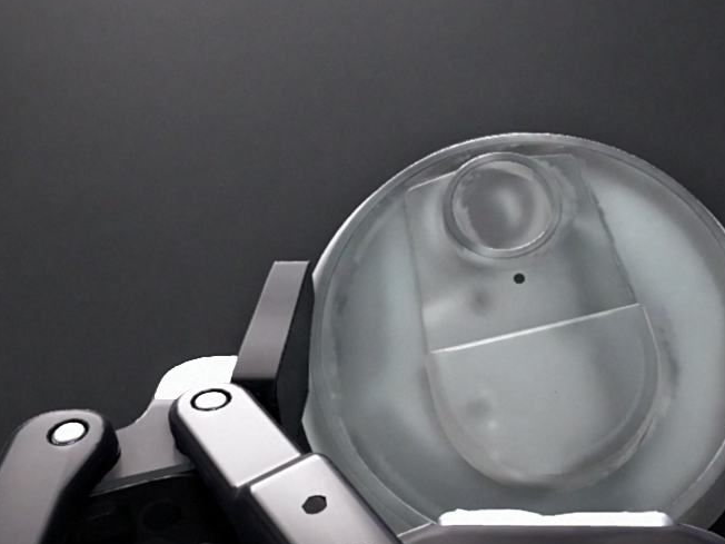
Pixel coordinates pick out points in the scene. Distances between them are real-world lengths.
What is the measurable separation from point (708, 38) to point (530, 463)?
0.433 feet

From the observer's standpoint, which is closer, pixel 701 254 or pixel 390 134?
pixel 701 254

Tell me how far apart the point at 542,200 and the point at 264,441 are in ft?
0.266

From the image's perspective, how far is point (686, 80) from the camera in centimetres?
23.3

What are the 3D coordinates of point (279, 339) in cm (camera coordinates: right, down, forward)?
(-1.3, 1.1, 16.0)

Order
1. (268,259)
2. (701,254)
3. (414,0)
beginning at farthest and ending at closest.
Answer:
(414,0), (268,259), (701,254)

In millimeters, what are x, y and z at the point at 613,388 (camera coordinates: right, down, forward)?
(43, 20, 167)

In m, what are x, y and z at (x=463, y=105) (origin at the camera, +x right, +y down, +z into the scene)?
(0.025, -0.041, 0.239)

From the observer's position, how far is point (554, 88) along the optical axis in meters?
0.238

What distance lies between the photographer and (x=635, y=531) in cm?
12.1

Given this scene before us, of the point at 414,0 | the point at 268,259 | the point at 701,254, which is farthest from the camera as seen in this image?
the point at 414,0

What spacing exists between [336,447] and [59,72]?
143 millimetres

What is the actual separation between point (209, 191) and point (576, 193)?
91 millimetres

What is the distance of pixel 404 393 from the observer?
0.183m

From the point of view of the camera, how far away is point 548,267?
0.609ft

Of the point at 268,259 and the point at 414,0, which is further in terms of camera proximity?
the point at 414,0

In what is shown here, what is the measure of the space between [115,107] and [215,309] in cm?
6.9

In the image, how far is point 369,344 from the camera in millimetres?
188

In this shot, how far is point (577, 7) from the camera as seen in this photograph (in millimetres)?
251

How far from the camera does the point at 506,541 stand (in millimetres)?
121

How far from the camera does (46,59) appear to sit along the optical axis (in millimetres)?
268

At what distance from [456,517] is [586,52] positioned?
151 millimetres
